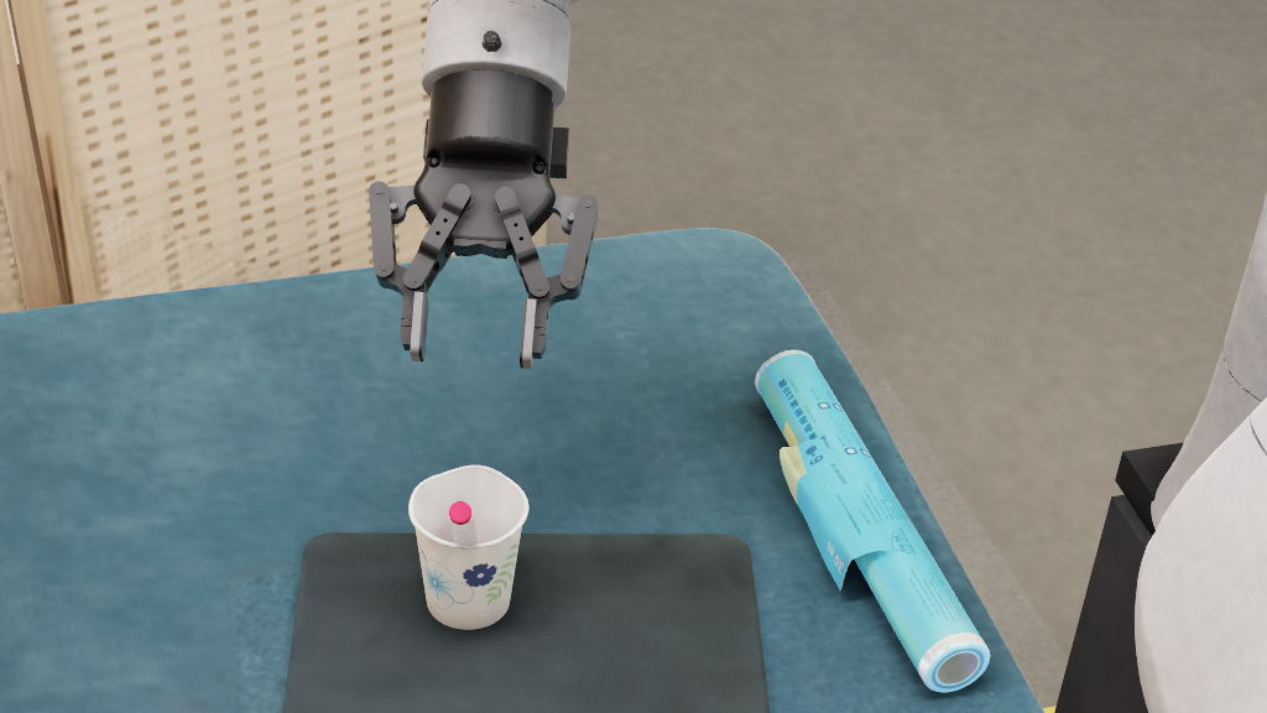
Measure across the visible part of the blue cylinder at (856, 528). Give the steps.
Physical size: about 6.2 cm
Edge pixels: (819, 551), (899, 503)
Size in pixels = sqrt((899 - 819)^2 + (551 - 503)^2) = 93 px
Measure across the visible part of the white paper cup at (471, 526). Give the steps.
Physical size: about 10.0 cm
Edge pixels: (460, 468), (491, 623)
Size in pixels = sqrt((491 - 460)^2 + (623 - 468)^2) = 158 px
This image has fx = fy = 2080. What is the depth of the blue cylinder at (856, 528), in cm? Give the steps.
Distance = focal length * physical size / size in pixels = 2080 * 6.2 / 93 = 138.7 cm
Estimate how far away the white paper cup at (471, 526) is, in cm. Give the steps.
Distance = focal length * physical size / size in pixels = 2080 * 10.0 / 158 = 131.6 cm
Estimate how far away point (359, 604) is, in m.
1.320
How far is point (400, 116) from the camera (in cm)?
189.4
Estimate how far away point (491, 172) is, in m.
1.238
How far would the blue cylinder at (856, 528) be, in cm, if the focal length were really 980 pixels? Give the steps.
Distance = focal length * physical size / size in pixels = 980 * 6.2 / 93 = 65.3 cm
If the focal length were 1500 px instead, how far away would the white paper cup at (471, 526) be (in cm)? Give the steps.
Distance = focal length * physical size / size in pixels = 1500 * 10.0 / 158 = 94.9 cm
